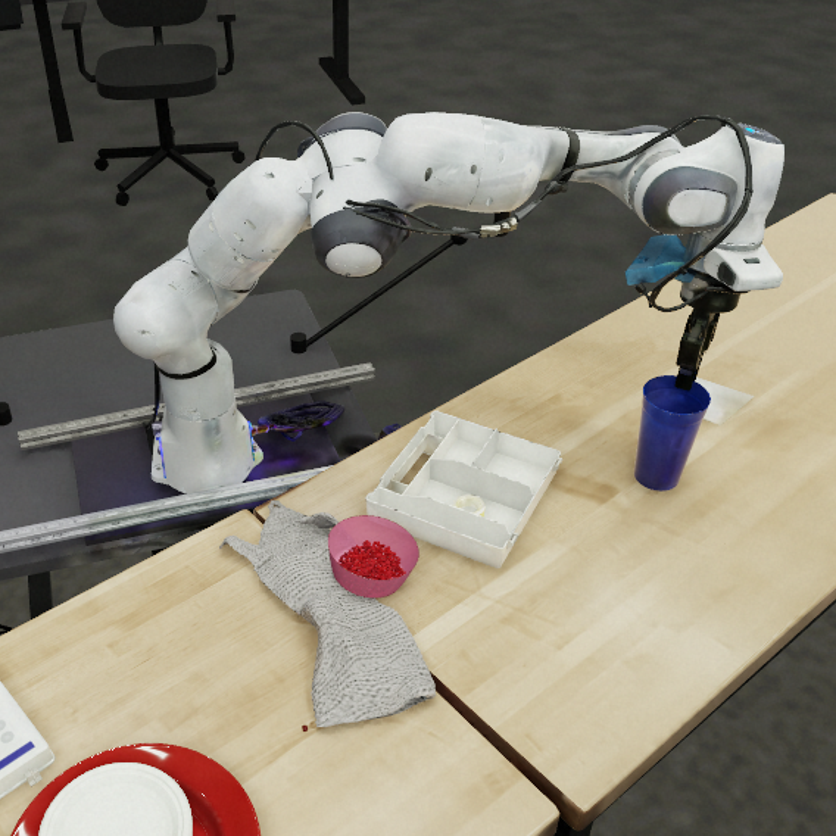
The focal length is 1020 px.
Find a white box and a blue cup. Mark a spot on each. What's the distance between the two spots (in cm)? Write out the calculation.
White box: at (470, 457), depth ≈ 152.1 cm
Blue cup: at (664, 467), depth ≈ 142.3 cm
Gap across the image ≈ 25.7 cm
Depth gap = 152.1 - 142.3 = 9.8 cm
Distance = sqrt(gap across the image^2 + depth gap^2) = sqrt(25.7^2 + 9.8^2) = 27.5 cm
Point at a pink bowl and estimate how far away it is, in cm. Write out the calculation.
Position in the image: (393, 535)
Edges: (329, 557), (419, 557)
Size in the image = 419 - 329 = 90 px
Real size ≈ 11.8 cm
Depth = focal length * real size / size in the image = 1020 * 11.8 / 90 = 133.7 cm
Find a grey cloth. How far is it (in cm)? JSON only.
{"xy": [352, 661], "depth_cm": 118.6}
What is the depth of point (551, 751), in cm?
113.2
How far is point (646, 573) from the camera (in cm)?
133.6
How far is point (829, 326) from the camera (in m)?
1.778
